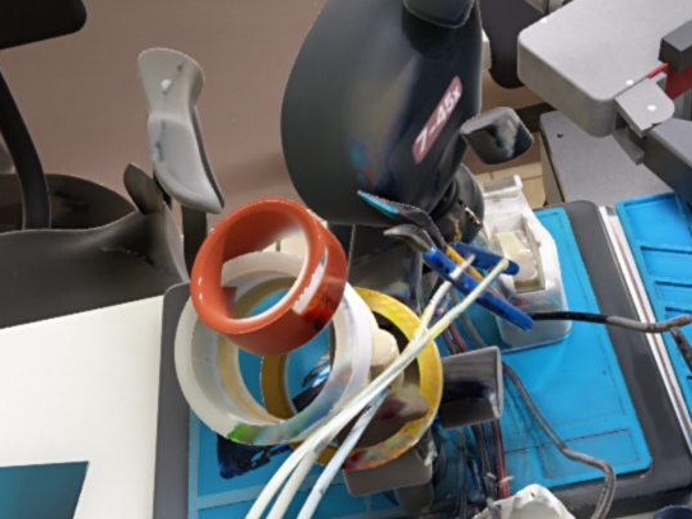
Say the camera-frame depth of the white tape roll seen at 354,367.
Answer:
46.8 centimeters
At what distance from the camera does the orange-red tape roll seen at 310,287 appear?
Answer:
44.6 centimeters
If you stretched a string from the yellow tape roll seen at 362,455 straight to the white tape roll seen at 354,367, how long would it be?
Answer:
7.2 centimeters
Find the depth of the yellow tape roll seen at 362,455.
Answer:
51.7 centimeters
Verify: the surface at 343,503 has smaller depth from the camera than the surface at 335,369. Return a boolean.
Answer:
False
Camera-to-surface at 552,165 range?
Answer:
151.1 centimeters
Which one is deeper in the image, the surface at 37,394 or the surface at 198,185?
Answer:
The surface at 198,185
